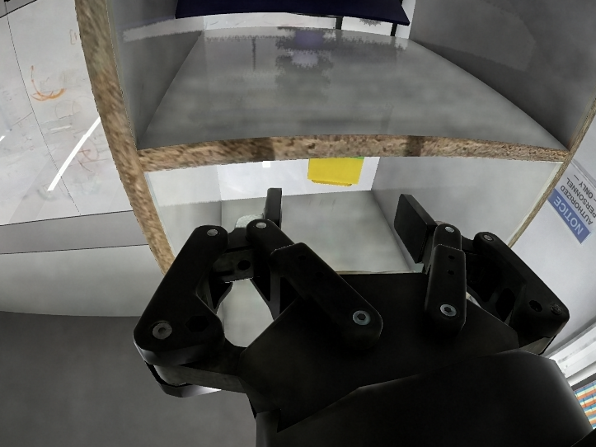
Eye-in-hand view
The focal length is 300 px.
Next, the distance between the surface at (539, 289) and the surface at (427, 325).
~5.5 centimeters
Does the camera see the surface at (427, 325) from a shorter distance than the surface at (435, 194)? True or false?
true
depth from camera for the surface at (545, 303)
~7.5 centimeters
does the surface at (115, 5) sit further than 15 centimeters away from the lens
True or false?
false
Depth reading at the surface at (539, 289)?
~8.2 centimeters
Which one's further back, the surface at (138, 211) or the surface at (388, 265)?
the surface at (388, 265)
